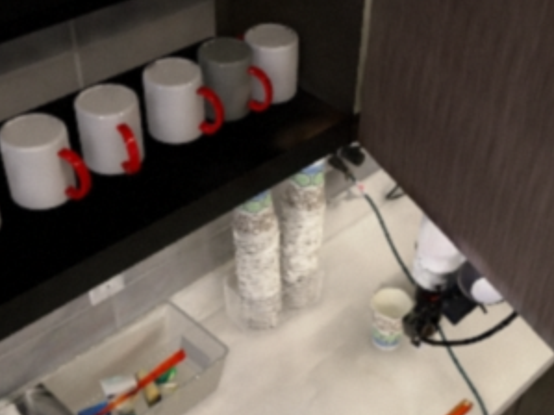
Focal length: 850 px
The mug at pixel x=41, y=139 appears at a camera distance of 1076mm.
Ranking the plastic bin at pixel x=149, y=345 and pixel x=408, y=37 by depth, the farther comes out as the plastic bin at pixel x=149, y=345.
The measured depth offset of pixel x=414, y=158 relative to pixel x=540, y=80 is 289mm.
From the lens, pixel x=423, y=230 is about 1506mm away.
